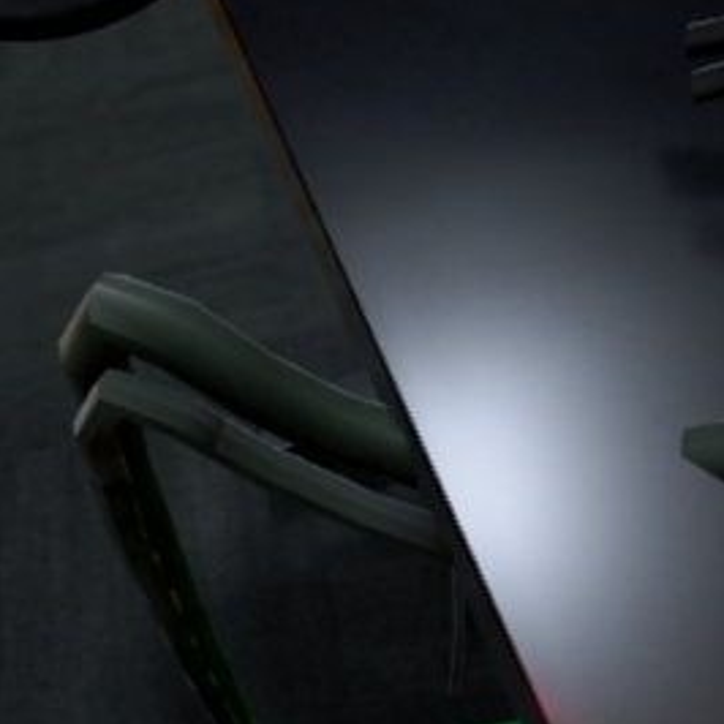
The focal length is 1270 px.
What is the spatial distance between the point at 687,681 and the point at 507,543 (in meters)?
0.026

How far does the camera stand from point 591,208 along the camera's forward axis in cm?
19.0

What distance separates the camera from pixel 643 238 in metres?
0.186

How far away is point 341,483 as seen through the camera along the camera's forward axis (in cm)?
17.1

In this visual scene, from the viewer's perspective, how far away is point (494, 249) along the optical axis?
0.615ft

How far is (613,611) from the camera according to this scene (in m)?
0.152

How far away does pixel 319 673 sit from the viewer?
1070 millimetres

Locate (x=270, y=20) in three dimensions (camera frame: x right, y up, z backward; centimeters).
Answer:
(-1.7, 6.1, -22.6)

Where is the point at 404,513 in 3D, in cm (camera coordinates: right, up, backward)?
(0.5, -2.0, -17.1)

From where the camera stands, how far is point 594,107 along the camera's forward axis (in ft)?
0.665

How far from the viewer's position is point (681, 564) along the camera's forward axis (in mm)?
155

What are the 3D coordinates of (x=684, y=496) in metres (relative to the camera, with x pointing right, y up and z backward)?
(0.039, -0.016, -0.160)

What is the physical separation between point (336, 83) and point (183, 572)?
0.348 ft

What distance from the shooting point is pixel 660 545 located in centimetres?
15.6
